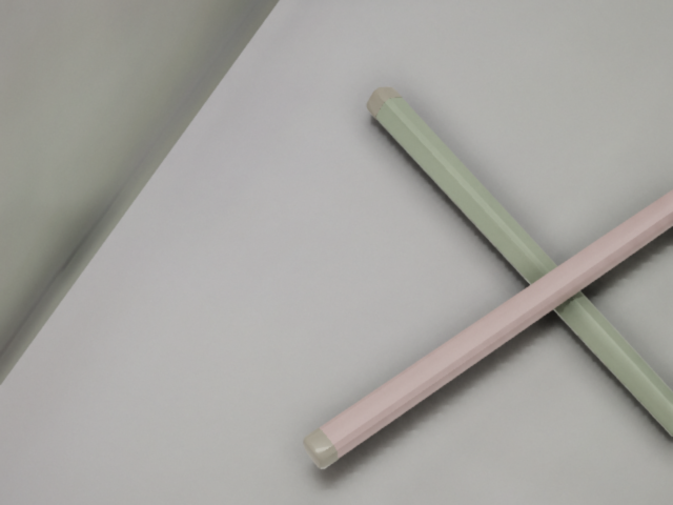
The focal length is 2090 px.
Question: How far back from the lens is the green chopstick at x=522, y=251? In cm, please. A rough figure will do.
Answer: 47

Question: I need to know: is the pink chopstick at x=442, y=370 over 100 centimetres from the camera?
Answer: No

Question: Check: the surface at x=160, y=417 nearer than 100 centimetres to camera?
Answer: Yes

